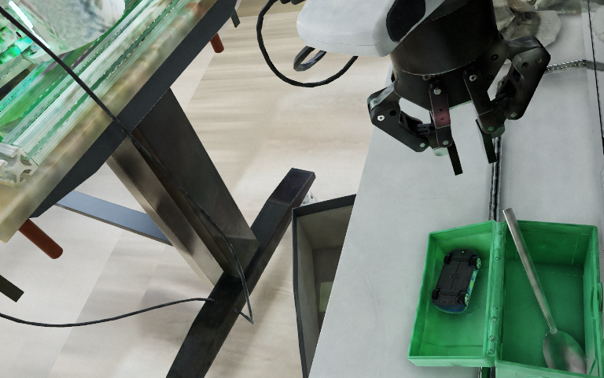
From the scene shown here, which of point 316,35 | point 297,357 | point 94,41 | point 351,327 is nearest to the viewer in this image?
point 316,35

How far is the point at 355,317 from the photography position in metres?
0.521

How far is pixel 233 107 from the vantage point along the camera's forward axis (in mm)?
1778

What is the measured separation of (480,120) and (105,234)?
4.533ft

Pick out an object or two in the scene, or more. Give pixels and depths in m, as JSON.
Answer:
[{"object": "silver spoon", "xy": [564, 355], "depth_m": 0.440}, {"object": "toy car", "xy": [459, 292], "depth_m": 0.476}]

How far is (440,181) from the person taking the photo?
600 millimetres

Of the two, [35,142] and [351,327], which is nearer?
[351,327]

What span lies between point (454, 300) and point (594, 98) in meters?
0.271

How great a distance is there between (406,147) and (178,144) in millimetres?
425

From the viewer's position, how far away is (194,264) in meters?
1.096

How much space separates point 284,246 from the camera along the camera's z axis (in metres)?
1.345

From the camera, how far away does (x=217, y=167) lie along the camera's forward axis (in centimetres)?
160.6

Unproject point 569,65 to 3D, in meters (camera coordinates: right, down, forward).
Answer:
(0.331, -0.153, 0.628)

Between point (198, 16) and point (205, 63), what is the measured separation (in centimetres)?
121.6

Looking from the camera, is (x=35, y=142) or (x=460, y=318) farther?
(x=35, y=142)

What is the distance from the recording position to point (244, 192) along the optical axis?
59.31 inches

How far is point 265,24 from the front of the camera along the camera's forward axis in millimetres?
2070

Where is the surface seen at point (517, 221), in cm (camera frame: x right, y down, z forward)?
(20.1, 3.0, 47.1)
